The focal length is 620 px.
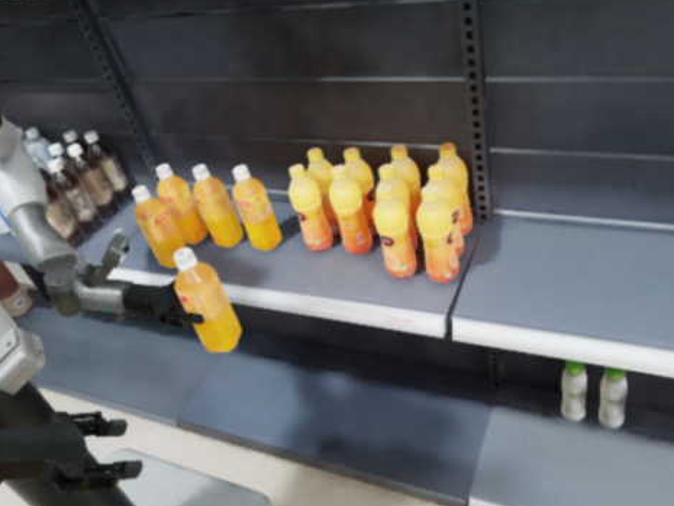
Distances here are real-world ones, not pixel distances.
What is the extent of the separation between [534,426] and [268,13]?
116.5 cm

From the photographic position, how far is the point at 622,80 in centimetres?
103.7

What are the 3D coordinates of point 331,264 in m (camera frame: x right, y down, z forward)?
(-0.012, 0.025, 1.348)

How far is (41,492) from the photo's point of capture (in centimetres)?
107.2

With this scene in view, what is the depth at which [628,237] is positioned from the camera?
3.940 feet

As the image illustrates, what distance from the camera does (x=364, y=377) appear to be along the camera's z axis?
183.0 centimetres

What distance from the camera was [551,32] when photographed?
1031 millimetres

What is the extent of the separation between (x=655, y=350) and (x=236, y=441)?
3.881 feet

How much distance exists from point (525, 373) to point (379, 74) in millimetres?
883

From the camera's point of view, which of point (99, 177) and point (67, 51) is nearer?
point (67, 51)

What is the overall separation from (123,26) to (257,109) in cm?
35.6

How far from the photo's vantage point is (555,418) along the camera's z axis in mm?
1576

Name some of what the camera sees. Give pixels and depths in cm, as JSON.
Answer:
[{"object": "white capped juice bottle", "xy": [207, 199], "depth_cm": 139.4}, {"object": "dark bottle", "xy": [119, 190], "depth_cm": 175.2}, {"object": "yellow capped orange juice bottle", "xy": [315, 226], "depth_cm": 134.2}, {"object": "small white bottle", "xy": [576, 384], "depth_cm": 147.1}]

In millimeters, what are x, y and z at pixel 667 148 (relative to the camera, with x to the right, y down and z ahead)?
(580, -183, 1082)

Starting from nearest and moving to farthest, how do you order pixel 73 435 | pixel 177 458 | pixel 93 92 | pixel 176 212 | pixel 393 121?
pixel 73 435, pixel 393 121, pixel 176 212, pixel 93 92, pixel 177 458

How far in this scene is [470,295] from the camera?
1.18m

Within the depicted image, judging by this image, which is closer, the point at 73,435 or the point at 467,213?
the point at 73,435

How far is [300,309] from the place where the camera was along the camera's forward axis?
4.257 feet
